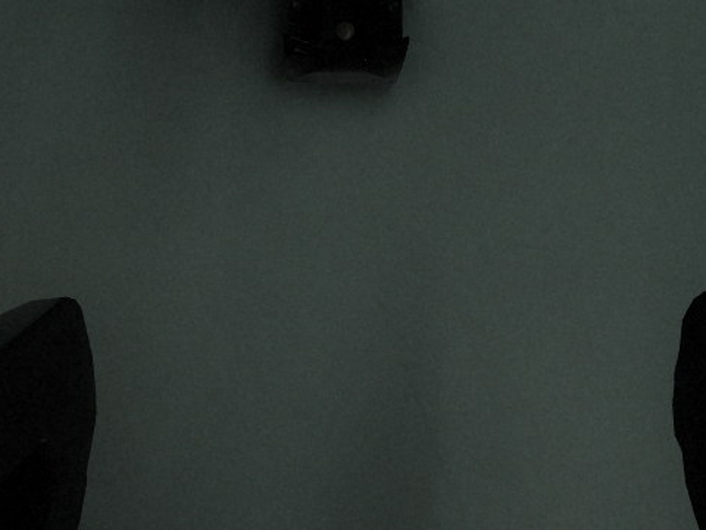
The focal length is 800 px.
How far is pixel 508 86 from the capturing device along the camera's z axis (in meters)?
0.164

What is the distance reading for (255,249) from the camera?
0.155 metres

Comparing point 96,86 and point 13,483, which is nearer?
point 13,483

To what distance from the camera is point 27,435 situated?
0.203ft

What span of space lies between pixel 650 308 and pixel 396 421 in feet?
0.177

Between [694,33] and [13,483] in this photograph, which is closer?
[13,483]

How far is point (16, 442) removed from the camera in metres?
0.060

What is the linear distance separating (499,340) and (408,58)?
0.198 ft

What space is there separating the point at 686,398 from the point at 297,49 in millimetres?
96

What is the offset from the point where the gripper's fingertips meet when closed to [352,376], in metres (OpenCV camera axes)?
(-0.003, 0.013, 0.070)

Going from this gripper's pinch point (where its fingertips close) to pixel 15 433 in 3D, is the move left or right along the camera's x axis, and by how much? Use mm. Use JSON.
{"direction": "left", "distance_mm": 29}

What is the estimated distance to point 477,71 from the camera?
0.539ft

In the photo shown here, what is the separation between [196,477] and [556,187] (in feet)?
0.294

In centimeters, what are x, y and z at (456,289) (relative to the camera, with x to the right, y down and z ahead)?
(2.0, 0.5, 15.6)

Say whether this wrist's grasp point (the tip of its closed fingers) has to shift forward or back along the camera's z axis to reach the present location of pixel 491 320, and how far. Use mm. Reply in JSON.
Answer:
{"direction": "forward", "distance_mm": 74}

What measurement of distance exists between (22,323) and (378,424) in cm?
9.3

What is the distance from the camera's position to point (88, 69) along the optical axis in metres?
0.161

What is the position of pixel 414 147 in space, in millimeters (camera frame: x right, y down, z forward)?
(12, -23, 161)

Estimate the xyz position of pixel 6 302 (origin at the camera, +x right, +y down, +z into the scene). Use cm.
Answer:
(-6.7, 0.7, 15.1)

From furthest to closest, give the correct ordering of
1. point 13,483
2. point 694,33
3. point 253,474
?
point 694,33
point 253,474
point 13,483

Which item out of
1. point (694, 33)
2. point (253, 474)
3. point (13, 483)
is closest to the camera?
point (13, 483)

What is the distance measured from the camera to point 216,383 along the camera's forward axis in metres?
0.150

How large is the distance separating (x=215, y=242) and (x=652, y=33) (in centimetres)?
9.9

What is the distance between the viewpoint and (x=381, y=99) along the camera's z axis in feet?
0.533

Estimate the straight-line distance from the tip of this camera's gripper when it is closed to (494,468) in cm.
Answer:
7.8

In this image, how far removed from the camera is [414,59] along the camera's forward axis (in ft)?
0.539
